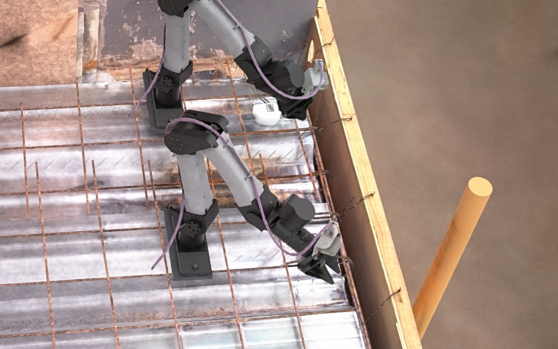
the point at (12, 216) distance to camera: 3.44 m
the point at (88, 147) depth estimate: 3.56 m
depth to the point at (126, 75): 3.84 m
line length the point at (88, 147) to the point at (332, 282): 0.81 m
the point at (126, 75) to the point at (91, 203) straight line: 0.49 m
the point at (91, 203) depth estimate: 3.51 m
the point at (164, 108) depth value: 3.62 m
